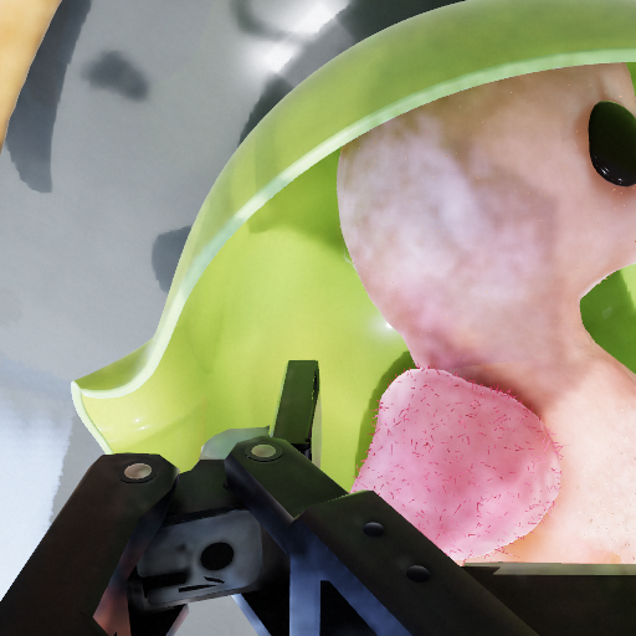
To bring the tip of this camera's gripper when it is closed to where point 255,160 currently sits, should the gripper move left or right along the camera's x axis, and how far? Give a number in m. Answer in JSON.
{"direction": "left", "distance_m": 0.049}

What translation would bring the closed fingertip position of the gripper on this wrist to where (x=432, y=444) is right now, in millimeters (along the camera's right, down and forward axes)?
(-10, 14, 5)

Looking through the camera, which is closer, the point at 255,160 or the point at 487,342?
the point at 255,160

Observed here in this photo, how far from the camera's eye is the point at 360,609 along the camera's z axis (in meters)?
0.084

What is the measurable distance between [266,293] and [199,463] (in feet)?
0.423

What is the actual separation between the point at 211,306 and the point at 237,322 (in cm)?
1.8

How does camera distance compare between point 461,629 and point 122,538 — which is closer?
point 461,629

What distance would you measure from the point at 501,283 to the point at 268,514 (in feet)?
0.301

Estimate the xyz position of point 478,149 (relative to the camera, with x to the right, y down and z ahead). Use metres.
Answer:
(0.035, -0.037, 0.165)

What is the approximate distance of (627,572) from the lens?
95 mm

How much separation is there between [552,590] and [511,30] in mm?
97

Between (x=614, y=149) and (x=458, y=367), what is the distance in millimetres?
62

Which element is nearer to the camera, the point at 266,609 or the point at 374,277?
the point at 266,609

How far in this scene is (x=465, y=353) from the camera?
0.186 metres

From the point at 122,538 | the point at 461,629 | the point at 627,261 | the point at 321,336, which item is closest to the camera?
the point at 461,629

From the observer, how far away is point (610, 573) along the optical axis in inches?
3.75

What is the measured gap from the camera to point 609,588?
0.303ft

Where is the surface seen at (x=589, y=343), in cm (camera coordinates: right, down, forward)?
(6.8, 0.6, 18.8)

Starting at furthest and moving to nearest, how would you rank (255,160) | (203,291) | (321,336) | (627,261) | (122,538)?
(321,336) → (203,291) → (627,261) → (255,160) → (122,538)

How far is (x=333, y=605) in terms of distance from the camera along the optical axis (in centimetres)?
9.5

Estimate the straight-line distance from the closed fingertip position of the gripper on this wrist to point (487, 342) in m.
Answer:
0.017

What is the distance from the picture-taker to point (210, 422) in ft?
0.744

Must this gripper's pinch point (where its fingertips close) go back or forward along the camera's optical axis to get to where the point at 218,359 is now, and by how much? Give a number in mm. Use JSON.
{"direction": "forward", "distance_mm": 64}

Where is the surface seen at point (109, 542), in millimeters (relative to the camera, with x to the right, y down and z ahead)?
(-26, 28, 95)

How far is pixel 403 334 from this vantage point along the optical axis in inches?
7.78

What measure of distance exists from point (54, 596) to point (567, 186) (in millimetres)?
132

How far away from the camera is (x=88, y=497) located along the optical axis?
0.104 meters
